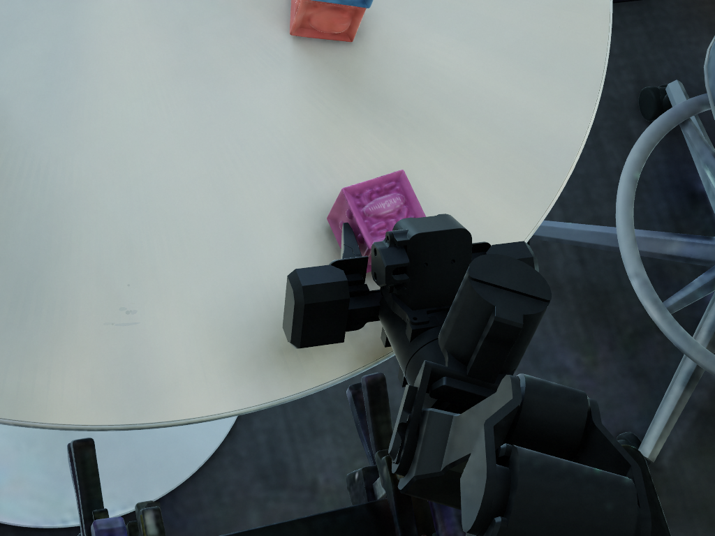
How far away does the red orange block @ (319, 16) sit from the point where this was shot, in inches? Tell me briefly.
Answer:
Looks like 47.7 inches.
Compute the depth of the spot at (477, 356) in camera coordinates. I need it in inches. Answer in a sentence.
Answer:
Its depth is about 37.0 inches.
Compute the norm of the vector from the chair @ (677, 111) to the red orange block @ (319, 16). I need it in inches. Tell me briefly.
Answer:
Looks like 47.0 inches.
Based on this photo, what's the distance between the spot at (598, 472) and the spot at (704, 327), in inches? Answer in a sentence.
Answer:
I'd say 63.7 inches.
